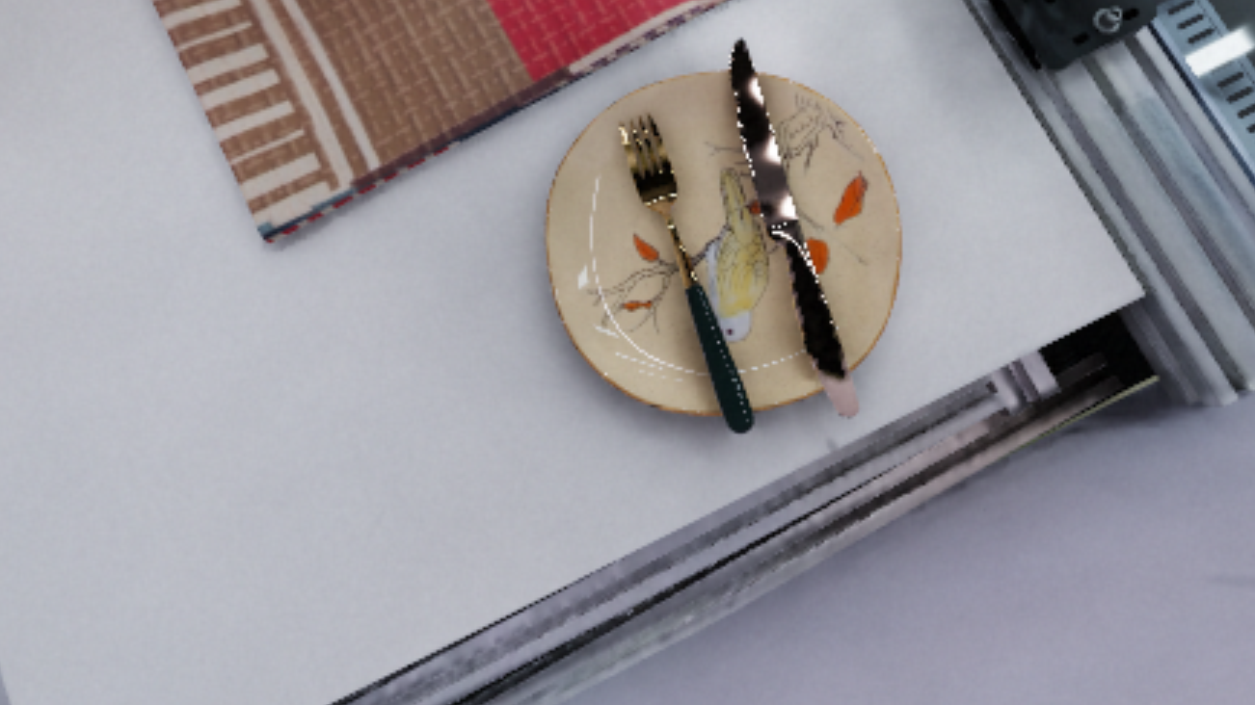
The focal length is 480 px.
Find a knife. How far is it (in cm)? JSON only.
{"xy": [790, 235], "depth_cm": 26.3}
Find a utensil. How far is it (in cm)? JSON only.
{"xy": [733, 394], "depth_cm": 24.8}
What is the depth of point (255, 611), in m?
0.28
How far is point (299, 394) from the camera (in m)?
0.29
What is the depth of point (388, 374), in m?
0.29
